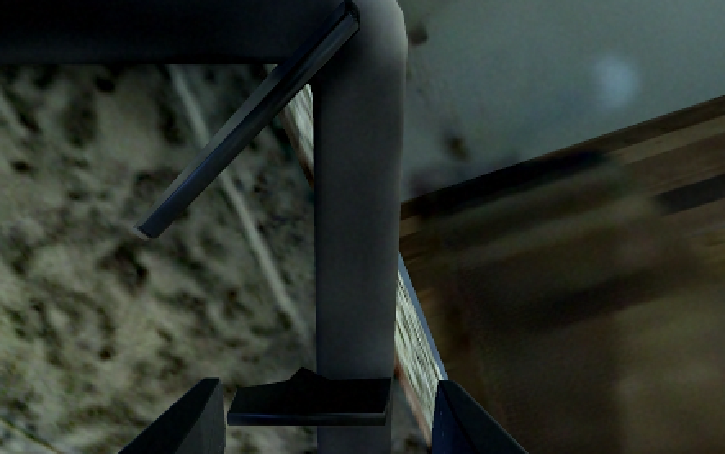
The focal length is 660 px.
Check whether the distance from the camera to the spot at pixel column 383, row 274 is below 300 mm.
Yes
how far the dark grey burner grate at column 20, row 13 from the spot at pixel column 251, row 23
About 40 mm
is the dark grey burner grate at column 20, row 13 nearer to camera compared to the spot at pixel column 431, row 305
Yes
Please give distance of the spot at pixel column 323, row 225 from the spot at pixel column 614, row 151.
About 913 mm
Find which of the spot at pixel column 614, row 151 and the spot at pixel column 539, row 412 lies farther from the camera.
The spot at pixel column 614, row 151
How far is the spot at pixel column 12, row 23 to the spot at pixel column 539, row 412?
About 569 mm
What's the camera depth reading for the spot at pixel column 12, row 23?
About 117 mm
